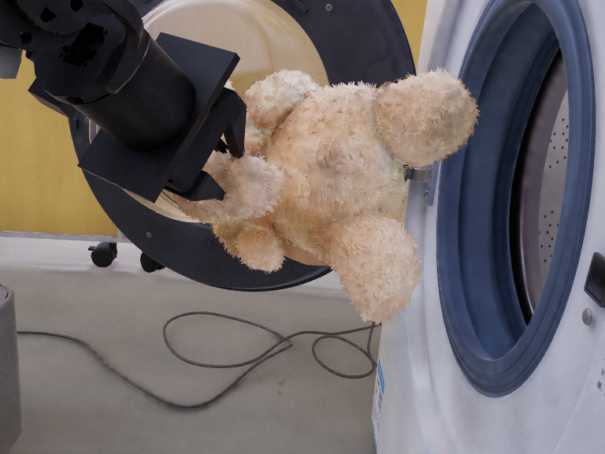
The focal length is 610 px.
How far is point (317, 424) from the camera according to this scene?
94.3 cm

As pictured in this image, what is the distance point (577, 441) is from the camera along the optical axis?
11.04 inches

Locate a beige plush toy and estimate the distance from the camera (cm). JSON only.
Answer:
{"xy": [317, 203], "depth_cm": 43.8}

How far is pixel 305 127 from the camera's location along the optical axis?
1.463 ft

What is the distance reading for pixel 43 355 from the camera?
3.483ft

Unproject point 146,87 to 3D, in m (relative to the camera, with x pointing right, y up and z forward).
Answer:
(-0.082, 0.074, 0.324)

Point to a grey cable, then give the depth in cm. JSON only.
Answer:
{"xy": [20, 331], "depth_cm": 112.0}

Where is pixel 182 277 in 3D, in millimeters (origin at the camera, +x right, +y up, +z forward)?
(-280, -117, 1425)

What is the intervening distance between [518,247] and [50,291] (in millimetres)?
1007

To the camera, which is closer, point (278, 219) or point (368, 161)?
point (368, 161)

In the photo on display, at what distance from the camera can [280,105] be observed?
18.31 inches

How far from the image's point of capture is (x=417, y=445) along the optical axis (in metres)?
0.588

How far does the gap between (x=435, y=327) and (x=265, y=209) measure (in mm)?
296

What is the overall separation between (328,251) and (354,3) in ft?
1.128

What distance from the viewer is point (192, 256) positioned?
31.98 inches

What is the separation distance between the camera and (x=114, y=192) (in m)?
0.825

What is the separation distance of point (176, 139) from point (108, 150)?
49mm

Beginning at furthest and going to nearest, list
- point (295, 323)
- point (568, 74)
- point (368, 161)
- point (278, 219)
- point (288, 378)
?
point (295, 323) → point (288, 378) → point (278, 219) → point (368, 161) → point (568, 74)

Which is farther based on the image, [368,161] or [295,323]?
[295,323]
